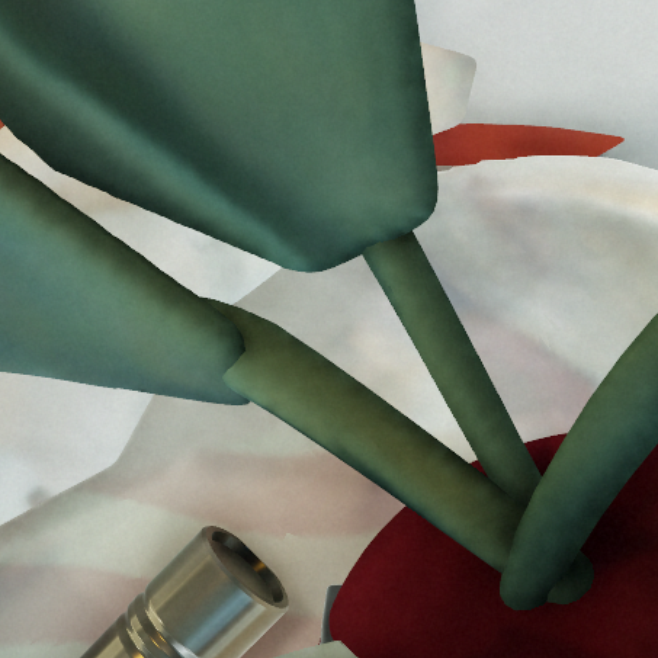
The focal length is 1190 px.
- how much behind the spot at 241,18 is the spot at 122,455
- Approximately 15.8 centimetres
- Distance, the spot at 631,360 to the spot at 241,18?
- Approximately 5.2 centimetres
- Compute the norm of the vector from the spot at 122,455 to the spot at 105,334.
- Approximately 14.7 centimetres
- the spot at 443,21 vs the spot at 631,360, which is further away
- The spot at 443,21
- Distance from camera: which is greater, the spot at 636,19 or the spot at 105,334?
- The spot at 636,19
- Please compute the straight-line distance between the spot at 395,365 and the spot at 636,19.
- Approximately 9.4 centimetres
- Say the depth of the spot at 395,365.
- Approximately 27.2 centimetres
